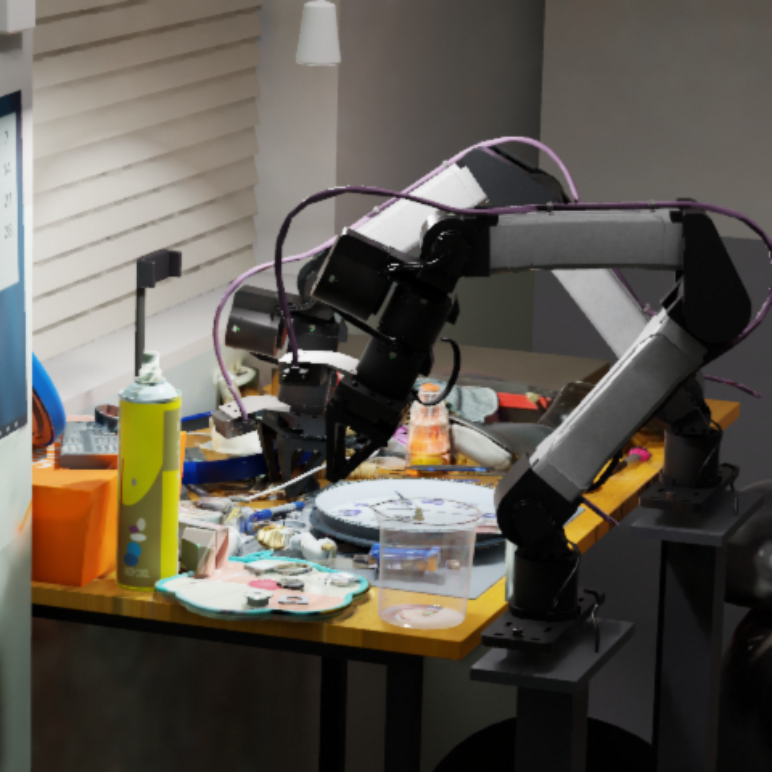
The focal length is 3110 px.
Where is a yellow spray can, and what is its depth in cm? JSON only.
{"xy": [151, 509], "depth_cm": 318.9}
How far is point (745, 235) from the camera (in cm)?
519.5
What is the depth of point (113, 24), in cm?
390.6
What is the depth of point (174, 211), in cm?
413.8
